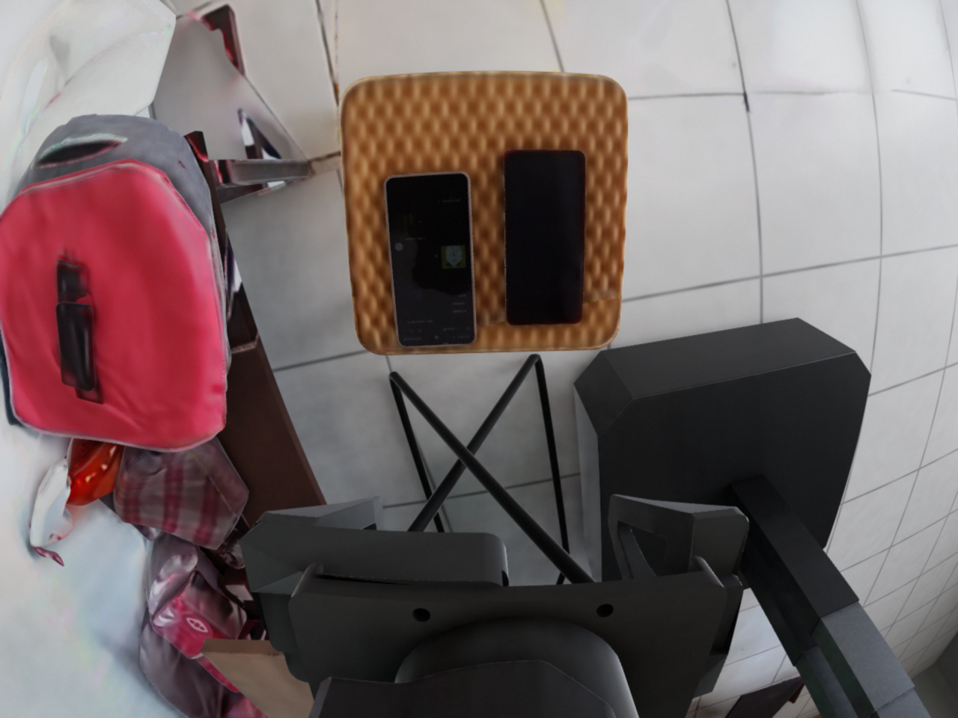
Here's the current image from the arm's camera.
[INFO] L/R offset from the gripper to the smartphone seen at (433, 203): 4.9 cm to the left
[INFO] left/right shift for the point at (174, 245): 29.4 cm to the left
[INFO] fingertip plane to the red bag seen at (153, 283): 20.8 cm
[INFO] gripper approach offset of the smartphone seen at (433, 203): 25.7 cm
